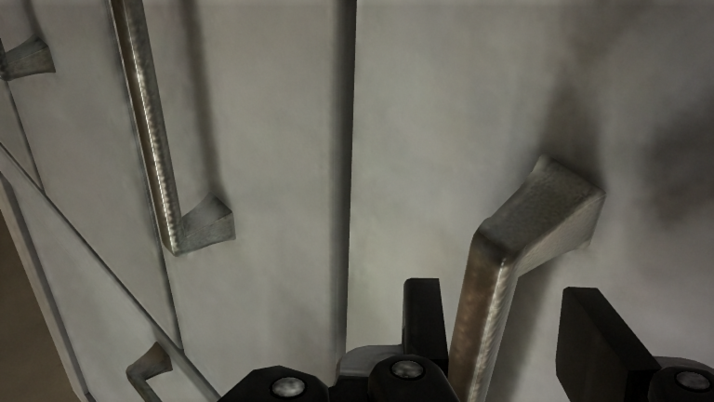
- Which way to the spot at x=386, y=274 from the tool tip, left or right?
- My answer: left.
- Which way to the spot at x=418, y=46 from the tool tip, left or right?
- My answer: left.
- Which way to the spot at x=535, y=334 from the tool tip, left or right?
- My answer: right.
